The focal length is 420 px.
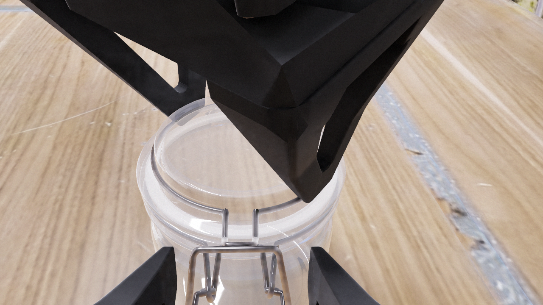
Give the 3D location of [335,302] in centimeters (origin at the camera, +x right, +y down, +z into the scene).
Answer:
(1.3, 3.0, 8.3)

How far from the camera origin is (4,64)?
382 millimetres

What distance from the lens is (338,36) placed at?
0.223 ft

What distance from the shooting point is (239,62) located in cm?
6.9

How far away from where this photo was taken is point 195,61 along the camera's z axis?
7.6cm

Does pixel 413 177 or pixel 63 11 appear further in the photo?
pixel 413 177

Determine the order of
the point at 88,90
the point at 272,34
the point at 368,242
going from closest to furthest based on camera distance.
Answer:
the point at 272,34, the point at 368,242, the point at 88,90

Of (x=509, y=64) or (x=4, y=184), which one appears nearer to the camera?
(x=4, y=184)

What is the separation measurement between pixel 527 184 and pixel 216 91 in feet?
0.90

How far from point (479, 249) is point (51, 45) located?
417 millimetres

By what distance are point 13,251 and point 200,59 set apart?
0.20 m

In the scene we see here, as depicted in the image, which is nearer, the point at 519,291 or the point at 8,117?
the point at 519,291

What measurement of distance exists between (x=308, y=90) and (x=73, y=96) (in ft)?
1.07

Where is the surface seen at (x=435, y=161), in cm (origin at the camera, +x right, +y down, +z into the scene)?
(11.5, 0.6, 29.4)

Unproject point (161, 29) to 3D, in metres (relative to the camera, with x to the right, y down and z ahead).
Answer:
(-0.021, -0.023, 0.079)

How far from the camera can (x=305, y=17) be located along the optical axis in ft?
0.22

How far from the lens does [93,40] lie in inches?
5.19

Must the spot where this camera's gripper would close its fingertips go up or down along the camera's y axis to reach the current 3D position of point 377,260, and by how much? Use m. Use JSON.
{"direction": "down", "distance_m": 0.027}

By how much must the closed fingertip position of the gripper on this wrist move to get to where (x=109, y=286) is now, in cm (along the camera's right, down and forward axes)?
(-7.2, 3.6, 9.1)

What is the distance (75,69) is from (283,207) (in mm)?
319

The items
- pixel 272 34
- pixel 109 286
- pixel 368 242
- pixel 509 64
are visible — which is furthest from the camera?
pixel 509 64

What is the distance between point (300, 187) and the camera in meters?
0.12

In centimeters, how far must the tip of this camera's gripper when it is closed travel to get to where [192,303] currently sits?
2.5

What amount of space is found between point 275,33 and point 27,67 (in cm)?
39.1

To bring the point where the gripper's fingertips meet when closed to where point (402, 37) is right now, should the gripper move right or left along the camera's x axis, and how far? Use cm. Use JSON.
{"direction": "right", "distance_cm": 3.9}

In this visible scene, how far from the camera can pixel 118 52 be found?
0.14 m

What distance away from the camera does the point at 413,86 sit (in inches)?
14.89
